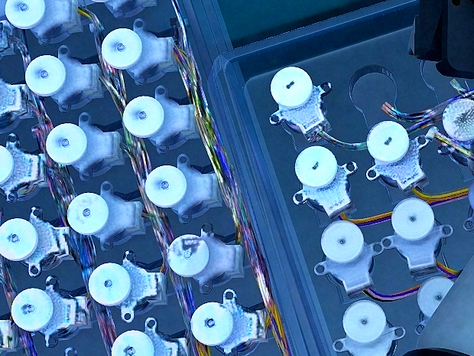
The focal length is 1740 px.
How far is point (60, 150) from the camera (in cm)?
91.3
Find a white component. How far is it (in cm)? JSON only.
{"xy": [311, 119], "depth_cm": 91.7}
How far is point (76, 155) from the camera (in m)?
0.912
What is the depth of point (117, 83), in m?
0.933
